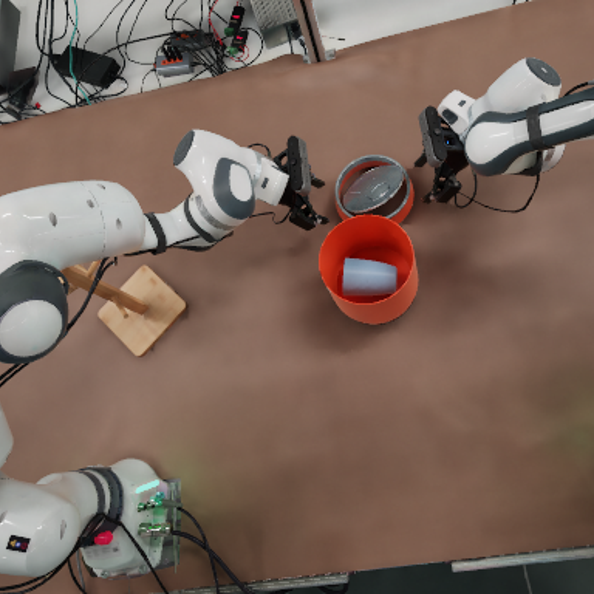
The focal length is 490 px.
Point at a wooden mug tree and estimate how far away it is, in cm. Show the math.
Pixel: (133, 308)
Edge pixels: (110, 329), (161, 278)
Apparent size = √((161 - 110)² + (329 - 278)²) = 72 px
Real size ≈ 16.2 cm
Distance from the camera = focal length × real size / apparent size = 490 × 16.2 / 72 = 110.2 cm
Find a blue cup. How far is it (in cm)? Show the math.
Pixel: (356, 273)
Edge pixels: (343, 276), (397, 276)
Apparent size = 397 - 343 = 54 px
Real size ≈ 10.9 cm
Distance from the camera = focal length × real size / apparent size = 490 × 10.9 / 54 = 98.9 cm
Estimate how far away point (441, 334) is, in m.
1.02
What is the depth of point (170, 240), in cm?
86.0
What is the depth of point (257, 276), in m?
1.12
